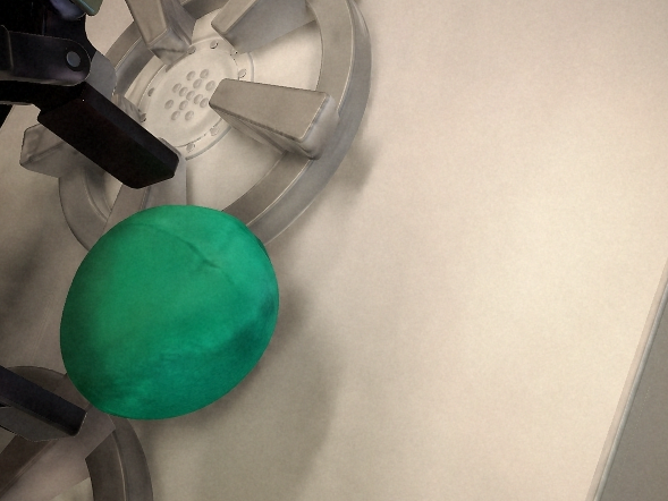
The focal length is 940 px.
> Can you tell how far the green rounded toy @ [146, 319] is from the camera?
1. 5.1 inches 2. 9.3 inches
2
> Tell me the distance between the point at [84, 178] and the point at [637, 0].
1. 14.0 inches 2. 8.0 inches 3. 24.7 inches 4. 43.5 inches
2
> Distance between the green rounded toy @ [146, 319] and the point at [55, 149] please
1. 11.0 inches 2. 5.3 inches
2
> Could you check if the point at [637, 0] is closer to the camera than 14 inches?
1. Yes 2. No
1
